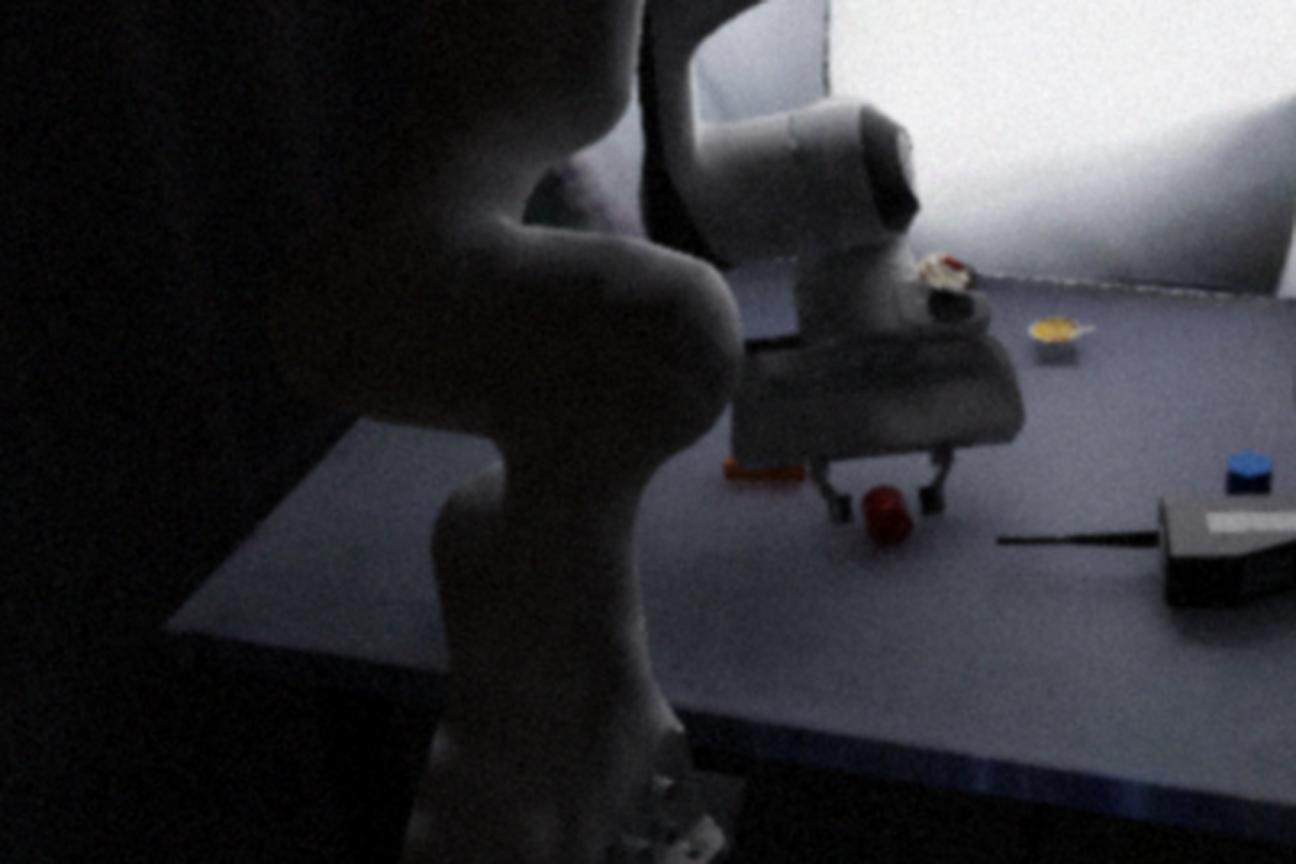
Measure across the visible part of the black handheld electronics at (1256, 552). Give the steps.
True size: about 7.1 cm
Opposite edges: (1255, 497), (1258, 602)
Size in the image = sqrt((1258 - 1255)^2 + (602 - 497)^2) = 105 px
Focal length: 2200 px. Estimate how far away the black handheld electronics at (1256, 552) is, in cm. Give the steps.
Distance from the camera = focal length * true size / size in the image = 2200 * 7.1 / 105 = 148.8 cm
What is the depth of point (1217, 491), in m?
1.513
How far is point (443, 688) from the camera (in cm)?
145.8
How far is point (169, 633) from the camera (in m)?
1.537
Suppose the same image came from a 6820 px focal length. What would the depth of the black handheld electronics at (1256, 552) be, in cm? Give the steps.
Distance from the camera = focal length * true size / size in the image = 6820 * 7.1 / 105 = 461.2 cm
